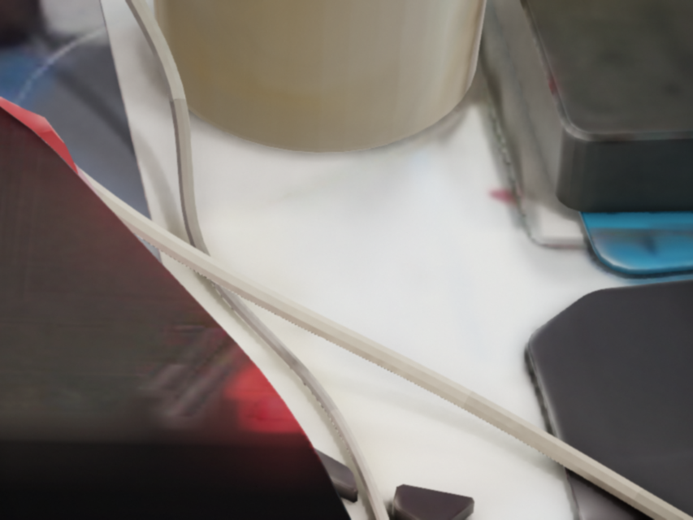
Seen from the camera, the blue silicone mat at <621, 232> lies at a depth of 61.6 cm.
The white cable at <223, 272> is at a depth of 57.5 cm.
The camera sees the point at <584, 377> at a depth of 58.6 cm.
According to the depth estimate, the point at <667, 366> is 58.9 cm from the camera.
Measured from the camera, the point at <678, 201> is 62.0 cm away.
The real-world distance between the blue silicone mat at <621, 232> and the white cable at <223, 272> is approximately 8.5 cm.
